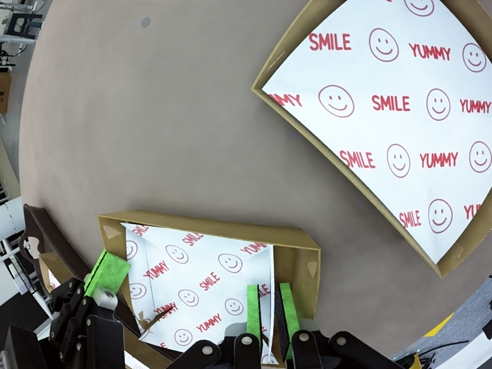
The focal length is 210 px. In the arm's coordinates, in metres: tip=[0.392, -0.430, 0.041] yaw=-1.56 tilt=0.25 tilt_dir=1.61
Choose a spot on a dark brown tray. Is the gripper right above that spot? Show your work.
Dark brown tray: pixel (52, 235)
Spot straight below the gripper: (268, 291)
Error right in the image ≈ -0.273 m
Error up in the image ≈ -0.012 m (measured parallel to the ground, though from here the point appears above the landing spot)
Image right, in the arm's axes = (cos(yaw), sin(yaw)) = (cos(-1.56), sin(-1.56)) = (0.011, -1.000)
Image up, in the arm's axes = (-sin(yaw), cos(yaw)) = (1.000, 0.011)
Move = error right × image right + error up × image up = -0.273 × (0.011, -1.000) + (-0.012) × (1.000, 0.011) = (-0.015, 0.273) m
Goal = tip + move = (0.392, -0.430) + (-0.015, 0.273) = (0.377, -0.157) m
Distance to move = √((-0.015)² + 0.273²) = 0.273 m
Lined up (within 0.02 m)? 0.273 ≥ 0.02, so no
